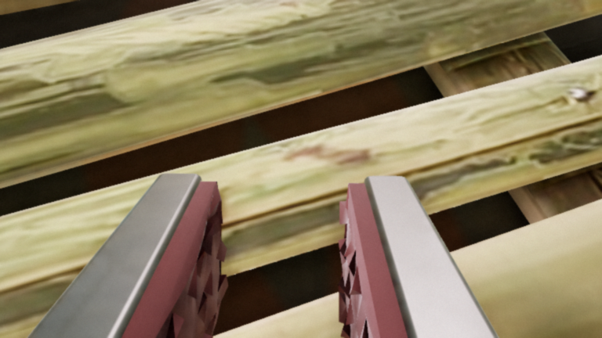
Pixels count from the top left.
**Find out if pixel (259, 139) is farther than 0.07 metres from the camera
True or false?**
true

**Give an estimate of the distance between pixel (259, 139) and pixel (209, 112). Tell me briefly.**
Roughly 0.03 metres in a straight line.

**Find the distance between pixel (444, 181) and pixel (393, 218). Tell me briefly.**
I get 0.04 metres.

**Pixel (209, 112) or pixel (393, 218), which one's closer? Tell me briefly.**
I'd say pixel (393, 218).

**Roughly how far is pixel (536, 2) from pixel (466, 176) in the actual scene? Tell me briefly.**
~0.05 metres

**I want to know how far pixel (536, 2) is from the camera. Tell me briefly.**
Looks like 0.13 metres.

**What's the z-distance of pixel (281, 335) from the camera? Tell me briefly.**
Estimated at 0.08 metres.

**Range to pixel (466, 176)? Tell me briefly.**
Pixel (466, 176) sits about 0.10 metres away.

